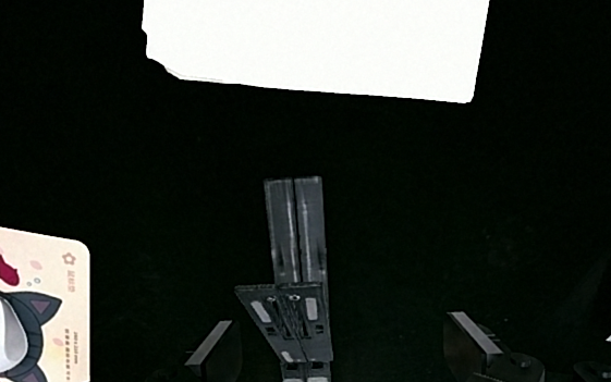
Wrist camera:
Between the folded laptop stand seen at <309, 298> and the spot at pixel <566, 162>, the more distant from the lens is the spot at pixel <566, 162>.
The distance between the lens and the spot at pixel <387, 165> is 359 millimetres.
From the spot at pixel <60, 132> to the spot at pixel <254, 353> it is 316 millimetres.
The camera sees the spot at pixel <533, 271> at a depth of 365 millimetres.
